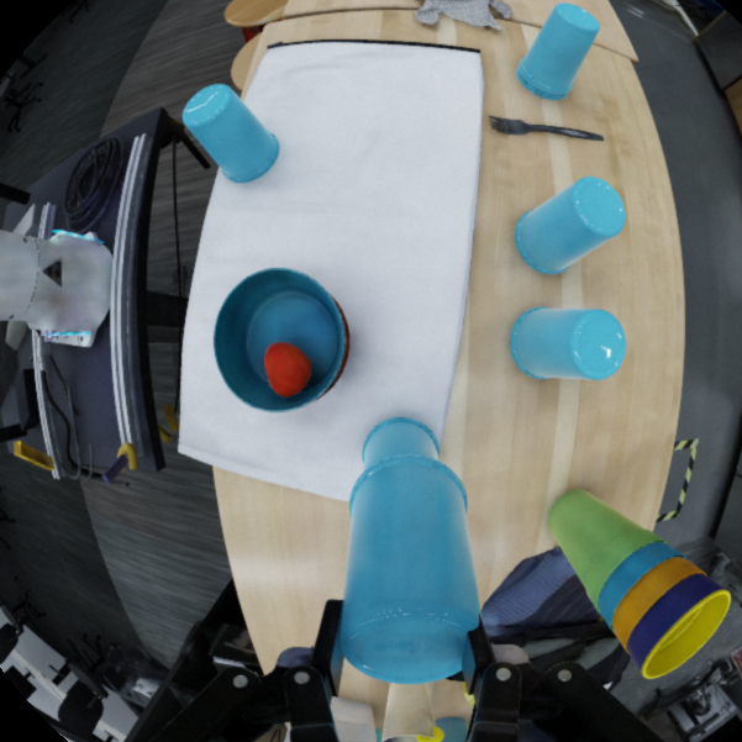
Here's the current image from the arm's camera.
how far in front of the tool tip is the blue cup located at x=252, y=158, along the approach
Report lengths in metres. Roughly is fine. That'd be 0.20 metres.
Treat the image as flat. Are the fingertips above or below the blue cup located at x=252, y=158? The fingertips appear below the blue cup located at x=252, y=158 in the image.
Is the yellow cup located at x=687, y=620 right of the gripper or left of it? It's right for the yellow cup located at x=687, y=620.
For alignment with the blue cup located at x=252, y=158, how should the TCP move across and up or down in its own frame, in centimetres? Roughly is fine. Move 15 centimetres left and 31 centimetres up.
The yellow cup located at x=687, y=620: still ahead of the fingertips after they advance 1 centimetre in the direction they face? Yes
